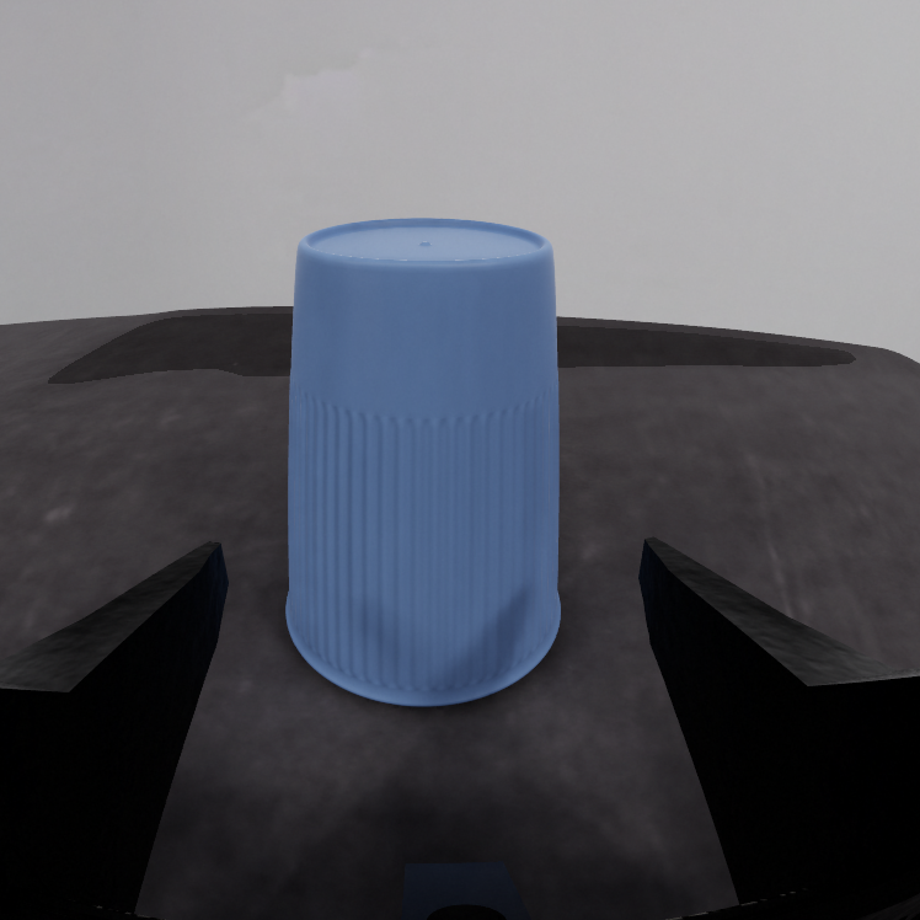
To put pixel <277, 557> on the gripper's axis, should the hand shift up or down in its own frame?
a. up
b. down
b. down
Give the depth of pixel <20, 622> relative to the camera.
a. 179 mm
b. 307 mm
a. 179 mm
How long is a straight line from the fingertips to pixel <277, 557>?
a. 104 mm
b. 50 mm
a. 104 mm
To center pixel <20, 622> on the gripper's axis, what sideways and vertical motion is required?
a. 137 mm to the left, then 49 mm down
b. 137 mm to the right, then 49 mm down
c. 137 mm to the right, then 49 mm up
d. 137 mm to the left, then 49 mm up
a. 137 mm to the left, then 49 mm down
